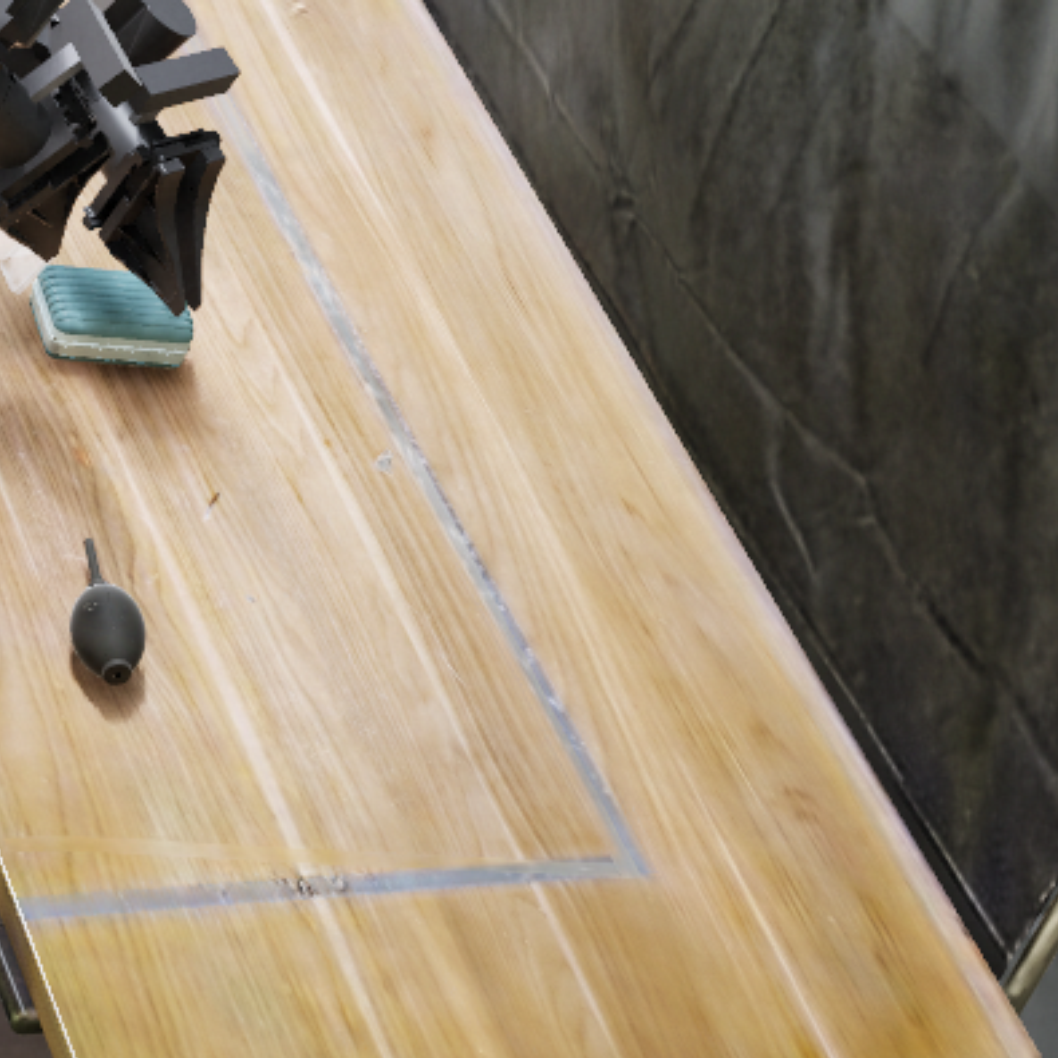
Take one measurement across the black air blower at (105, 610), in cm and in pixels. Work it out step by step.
Actual size ≈ 5.0 cm
Edge pixels: (70, 635), (129, 594)
Size in the image = sqrt((129 - 70)^2 + (635 - 594)^2) = 72 px
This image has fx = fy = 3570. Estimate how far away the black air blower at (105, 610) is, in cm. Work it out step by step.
Distance = focal length * actual size / size in the image = 3570 * 5.0 / 72 = 247.9 cm
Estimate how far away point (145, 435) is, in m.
2.73
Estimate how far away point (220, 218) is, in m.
2.98
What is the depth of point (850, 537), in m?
2.85
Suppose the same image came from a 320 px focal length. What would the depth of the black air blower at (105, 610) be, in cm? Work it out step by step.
Distance = focal length * actual size / size in the image = 320 * 5.0 / 72 = 22.2 cm
